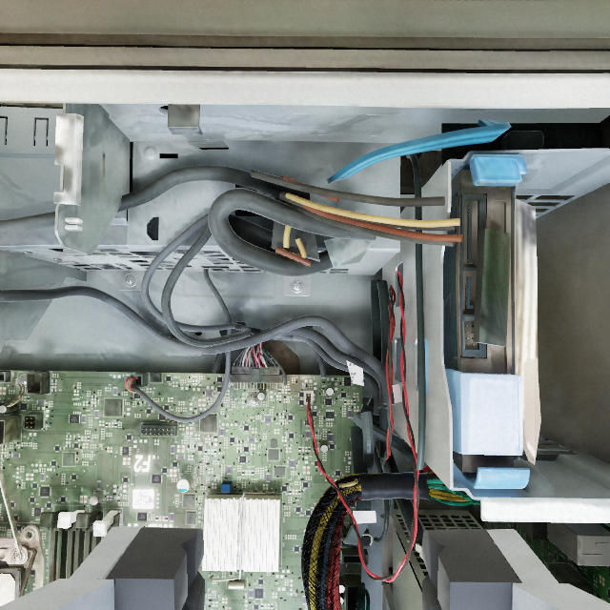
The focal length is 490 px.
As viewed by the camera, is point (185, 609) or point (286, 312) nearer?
point (185, 609)

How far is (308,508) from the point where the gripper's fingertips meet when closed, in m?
0.220

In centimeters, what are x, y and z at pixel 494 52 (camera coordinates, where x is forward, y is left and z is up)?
(15.4, -5.9, 7.9)

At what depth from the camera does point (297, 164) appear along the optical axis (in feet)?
0.732

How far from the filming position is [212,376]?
0.298 meters

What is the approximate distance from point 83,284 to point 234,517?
6.75 inches

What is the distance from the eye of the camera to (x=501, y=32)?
15.8cm

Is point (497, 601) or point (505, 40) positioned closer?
point (497, 601)

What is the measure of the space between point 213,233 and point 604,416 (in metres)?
0.171

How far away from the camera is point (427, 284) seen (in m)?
0.192

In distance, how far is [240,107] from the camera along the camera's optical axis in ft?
0.620

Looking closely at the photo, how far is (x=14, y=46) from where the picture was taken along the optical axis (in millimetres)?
156

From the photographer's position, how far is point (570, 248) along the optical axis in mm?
220

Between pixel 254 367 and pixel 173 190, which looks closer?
pixel 173 190

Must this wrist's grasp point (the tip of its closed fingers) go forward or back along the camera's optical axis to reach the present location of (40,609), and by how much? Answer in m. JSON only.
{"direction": "back", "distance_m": 0.026}

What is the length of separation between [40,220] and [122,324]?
0.362 ft

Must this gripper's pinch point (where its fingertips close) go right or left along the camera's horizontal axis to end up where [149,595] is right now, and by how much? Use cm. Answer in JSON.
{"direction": "left", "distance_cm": 2.3}

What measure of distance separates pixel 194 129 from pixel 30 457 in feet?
0.786

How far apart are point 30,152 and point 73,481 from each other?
0.624 ft

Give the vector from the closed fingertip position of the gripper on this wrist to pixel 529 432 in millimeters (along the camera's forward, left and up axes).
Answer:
(79, -74, 2)

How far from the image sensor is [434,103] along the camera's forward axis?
15.2cm

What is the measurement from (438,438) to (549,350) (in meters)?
0.101

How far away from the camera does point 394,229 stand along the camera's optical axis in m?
0.171

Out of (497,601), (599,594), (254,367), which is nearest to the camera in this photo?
(497,601)

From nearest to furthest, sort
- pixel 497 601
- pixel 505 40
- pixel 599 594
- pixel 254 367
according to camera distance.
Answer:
pixel 497 601 < pixel 505 40 < pixel 599 594 < pixel 254 367

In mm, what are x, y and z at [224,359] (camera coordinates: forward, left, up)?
(309, 51, -34)

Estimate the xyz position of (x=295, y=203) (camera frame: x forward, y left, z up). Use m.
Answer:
(0.193, 0.004, 0.040)
